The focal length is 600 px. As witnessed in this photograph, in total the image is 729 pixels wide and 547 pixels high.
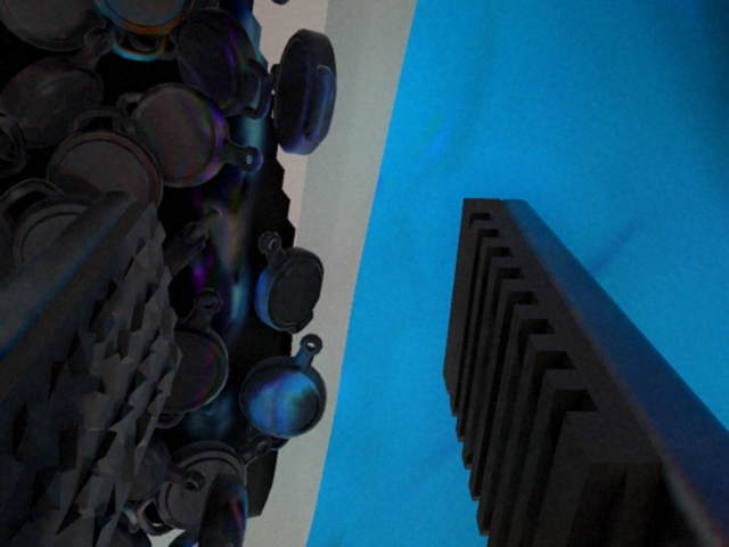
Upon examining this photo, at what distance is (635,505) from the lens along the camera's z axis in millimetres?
32

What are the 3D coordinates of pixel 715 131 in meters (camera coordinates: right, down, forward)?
(0.053, -0.021, 0.090)

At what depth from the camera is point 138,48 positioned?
15.6cm

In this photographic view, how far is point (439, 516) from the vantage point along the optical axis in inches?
4.85

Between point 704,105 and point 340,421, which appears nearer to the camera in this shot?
point 704,105

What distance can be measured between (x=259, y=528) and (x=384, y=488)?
12.2 cm

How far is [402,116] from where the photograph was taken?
0.098m

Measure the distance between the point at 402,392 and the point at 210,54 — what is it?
9.3 centimetres

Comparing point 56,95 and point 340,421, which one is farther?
point 56,95

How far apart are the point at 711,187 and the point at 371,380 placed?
6.5cm

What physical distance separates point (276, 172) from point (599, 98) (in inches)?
4.33

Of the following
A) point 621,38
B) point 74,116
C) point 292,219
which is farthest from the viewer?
point 292,219

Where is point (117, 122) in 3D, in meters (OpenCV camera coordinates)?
(-0.064, -0.039, 0.155)

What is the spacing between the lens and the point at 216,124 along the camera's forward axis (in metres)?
0.148

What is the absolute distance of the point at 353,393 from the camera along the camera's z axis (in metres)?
0.113

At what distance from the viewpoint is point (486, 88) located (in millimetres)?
95

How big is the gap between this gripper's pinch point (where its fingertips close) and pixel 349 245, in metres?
0.100

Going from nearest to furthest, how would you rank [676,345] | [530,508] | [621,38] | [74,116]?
1. [530,508]
2. [621,38]
3. [676,345]
4. [74,116]

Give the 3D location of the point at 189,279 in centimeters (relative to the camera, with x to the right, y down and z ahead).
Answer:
(-4.9, 0.2, 16.7)

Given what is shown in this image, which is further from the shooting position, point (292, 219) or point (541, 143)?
point (292, 219)

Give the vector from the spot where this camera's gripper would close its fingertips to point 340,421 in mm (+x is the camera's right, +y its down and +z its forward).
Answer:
(1, 26, 44)

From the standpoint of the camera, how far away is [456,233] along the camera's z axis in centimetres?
10.3

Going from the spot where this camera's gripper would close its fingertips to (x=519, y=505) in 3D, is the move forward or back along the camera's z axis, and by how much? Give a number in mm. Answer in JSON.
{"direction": "back", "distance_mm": 27}

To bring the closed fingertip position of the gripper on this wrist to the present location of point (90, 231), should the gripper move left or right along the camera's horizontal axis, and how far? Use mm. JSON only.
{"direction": "left", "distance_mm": 20}

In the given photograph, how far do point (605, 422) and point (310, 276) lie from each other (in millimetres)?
152

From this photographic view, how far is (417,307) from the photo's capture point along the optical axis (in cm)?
10.7

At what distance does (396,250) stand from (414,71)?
0.098ft
